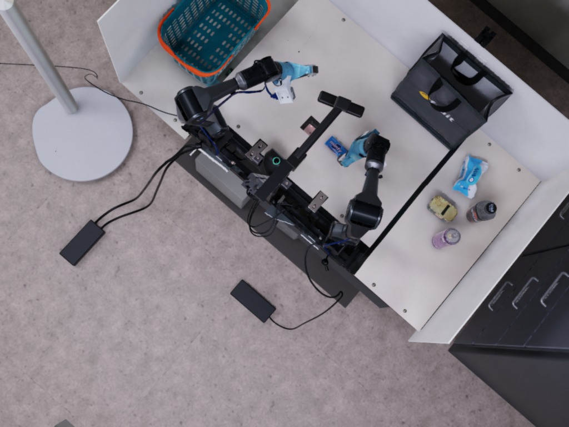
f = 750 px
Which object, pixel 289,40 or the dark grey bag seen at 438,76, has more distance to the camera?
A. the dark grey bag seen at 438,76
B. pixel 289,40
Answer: B
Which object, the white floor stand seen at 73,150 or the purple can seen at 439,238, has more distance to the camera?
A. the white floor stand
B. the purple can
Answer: A
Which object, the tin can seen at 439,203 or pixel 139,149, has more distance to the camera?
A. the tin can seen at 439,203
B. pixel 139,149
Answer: B
